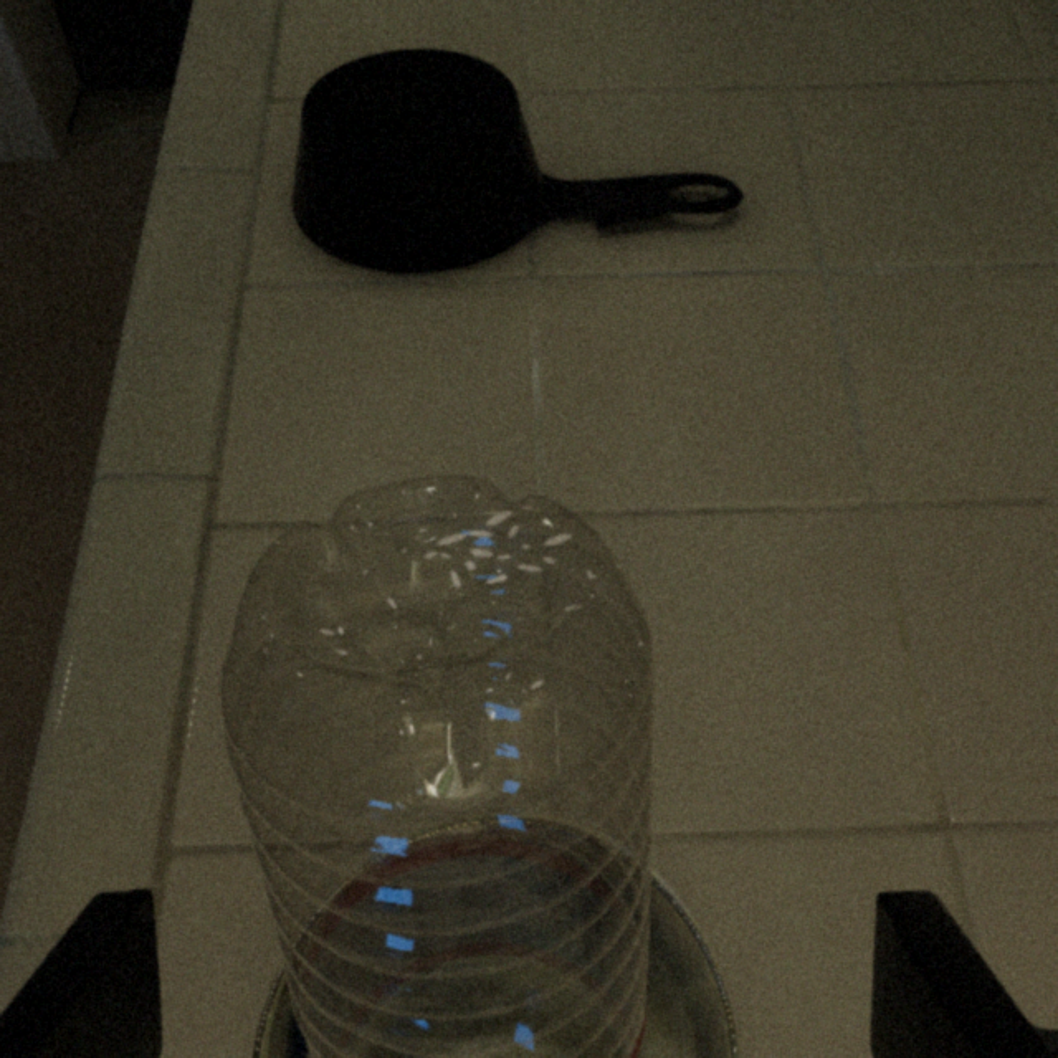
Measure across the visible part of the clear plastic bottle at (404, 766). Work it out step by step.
Actual size: about 5.9 cm
Opposite edges: (230, 766), (652, 766)
Size in pixels = 652 - 230 = 422 px
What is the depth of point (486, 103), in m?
0.46
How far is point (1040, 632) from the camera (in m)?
0.39
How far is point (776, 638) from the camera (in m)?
0.39
